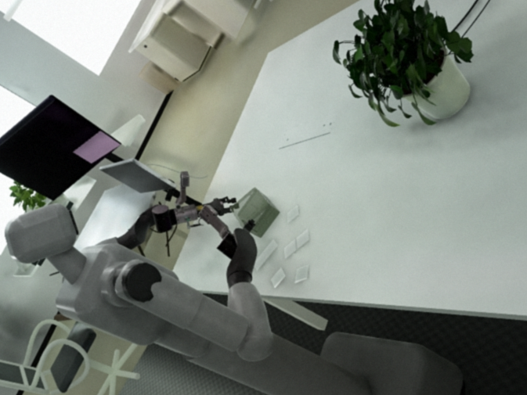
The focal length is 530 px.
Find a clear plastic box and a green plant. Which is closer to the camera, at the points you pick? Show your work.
Clear plastic box: pixel (265, 218), depth: about 170.2 cm
Green plant: pixel (412, 62), depth: about 117.8 cm
Comparison: 117.8 < 170.2
Answer: green plant
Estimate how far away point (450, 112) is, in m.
1.287
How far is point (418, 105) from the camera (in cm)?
129.5
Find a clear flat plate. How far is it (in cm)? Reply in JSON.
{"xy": [302, 240], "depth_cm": 154.8}
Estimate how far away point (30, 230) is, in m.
1.195
